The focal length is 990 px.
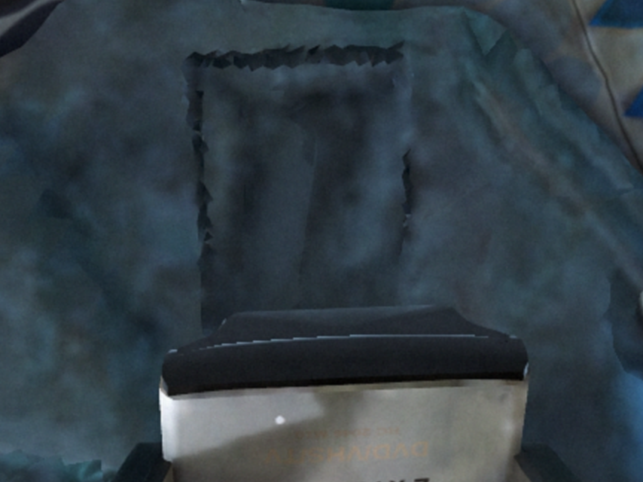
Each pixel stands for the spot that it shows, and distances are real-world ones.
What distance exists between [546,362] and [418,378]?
119 millimetres

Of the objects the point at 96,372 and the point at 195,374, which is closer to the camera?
the point at 195,374

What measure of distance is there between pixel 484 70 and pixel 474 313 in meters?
0.06

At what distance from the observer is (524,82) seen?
0.24 metres

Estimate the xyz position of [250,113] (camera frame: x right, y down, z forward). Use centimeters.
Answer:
(-1.8, -3.1, 24.7)

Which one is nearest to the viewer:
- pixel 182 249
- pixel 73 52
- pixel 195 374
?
pixel 195 374

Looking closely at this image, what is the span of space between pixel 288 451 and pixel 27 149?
0.427 ft

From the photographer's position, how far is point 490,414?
5.30 inches

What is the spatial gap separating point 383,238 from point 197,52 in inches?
2.56

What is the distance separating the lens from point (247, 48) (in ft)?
0.77

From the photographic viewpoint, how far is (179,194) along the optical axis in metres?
0.25

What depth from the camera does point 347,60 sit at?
0.24 metres

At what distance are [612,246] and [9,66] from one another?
5.86 inches

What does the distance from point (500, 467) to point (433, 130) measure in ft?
0.39

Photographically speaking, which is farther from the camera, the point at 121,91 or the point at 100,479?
the point at 100,479

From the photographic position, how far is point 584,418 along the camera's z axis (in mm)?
249

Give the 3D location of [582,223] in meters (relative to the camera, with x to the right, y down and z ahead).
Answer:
(0.063, -0.004, 0.239)

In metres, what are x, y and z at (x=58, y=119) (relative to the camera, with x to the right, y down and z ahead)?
(-0.062, -0.029, 0.235)

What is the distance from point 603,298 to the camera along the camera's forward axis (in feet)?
0.80

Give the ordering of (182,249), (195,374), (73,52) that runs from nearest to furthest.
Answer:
(195,374)
(73,52)
(182,249)

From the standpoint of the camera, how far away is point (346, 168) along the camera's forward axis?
258 millimetres

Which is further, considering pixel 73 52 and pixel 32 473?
pixel 32 473

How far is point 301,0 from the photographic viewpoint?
9.70 inches
